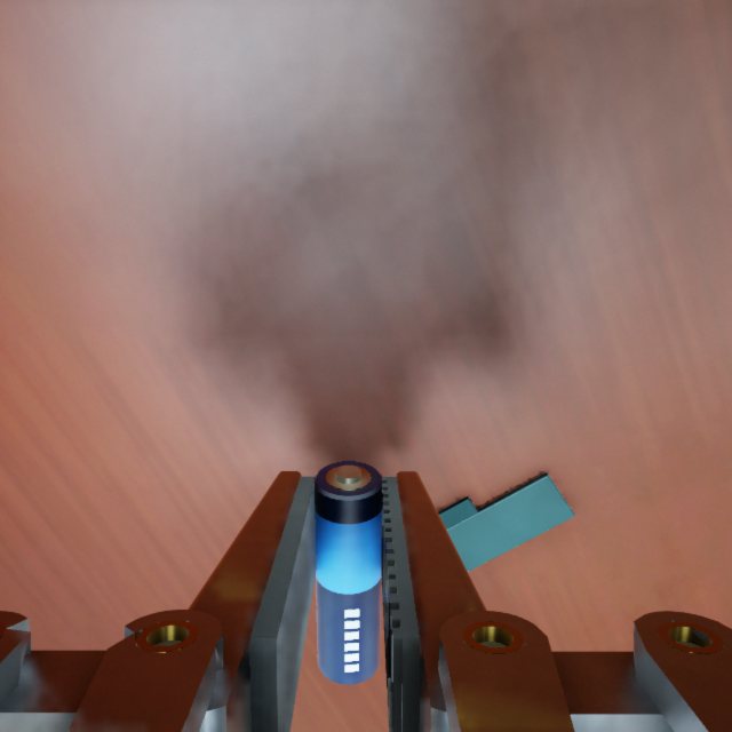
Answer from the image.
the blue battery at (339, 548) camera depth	0.135 m.
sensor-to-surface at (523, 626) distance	0.070 m.
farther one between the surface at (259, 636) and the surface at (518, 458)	The surface at (518, 458).
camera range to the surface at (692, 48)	0.141 m.
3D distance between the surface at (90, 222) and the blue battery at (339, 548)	0.090 m.
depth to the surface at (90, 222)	0.155 m.
